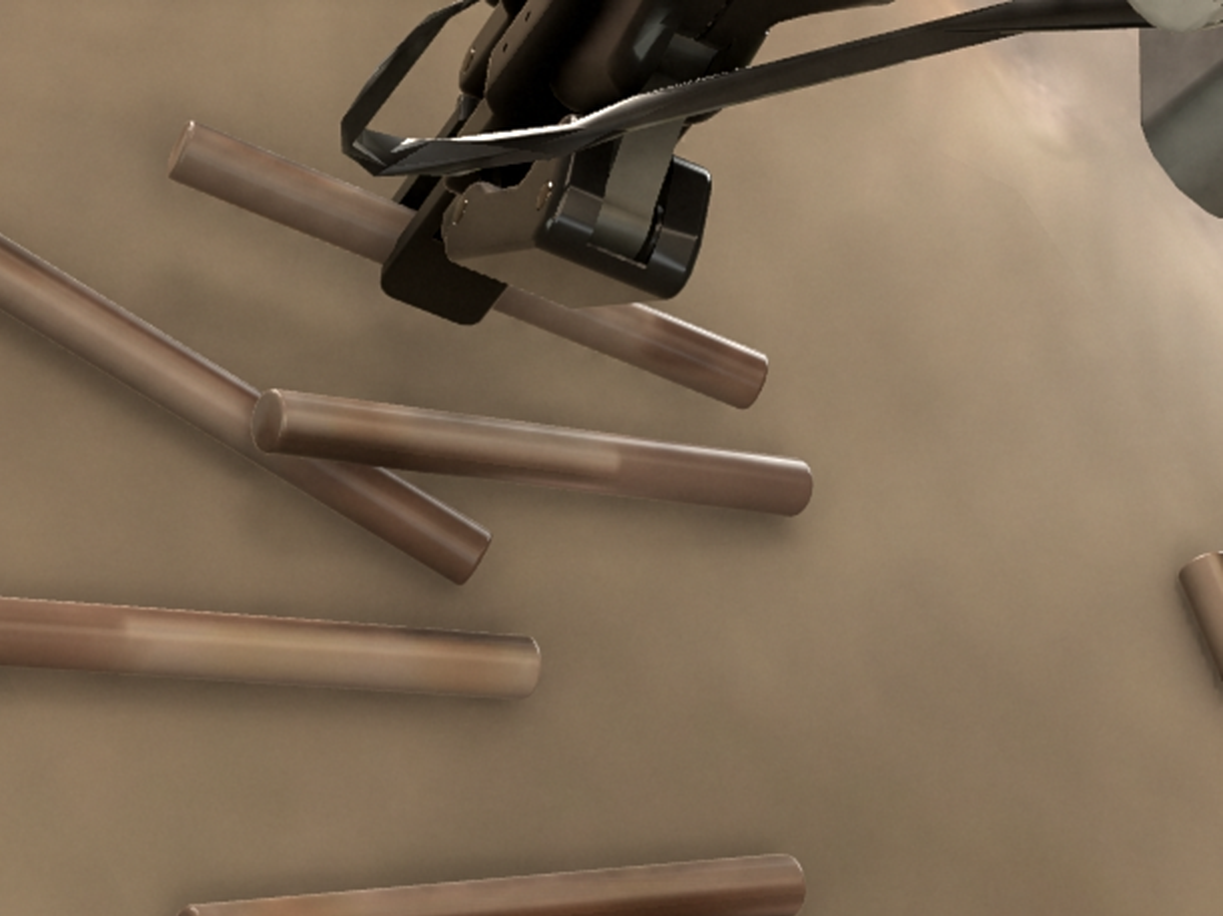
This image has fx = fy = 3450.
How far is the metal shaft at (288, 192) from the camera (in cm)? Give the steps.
Real size ≈ 4.6 cm
Endpoints: (172, 146), (398, 237)
Size in the image = sqrt((398 - 172)^2 + (237 - 146)^2) = 244 px
Depth = focal length * real size / size in the image = 3450 * 4.6 / 244 = 65.0 cm
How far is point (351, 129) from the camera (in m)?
0.491
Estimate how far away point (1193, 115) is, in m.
0.537
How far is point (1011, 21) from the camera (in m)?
0.542
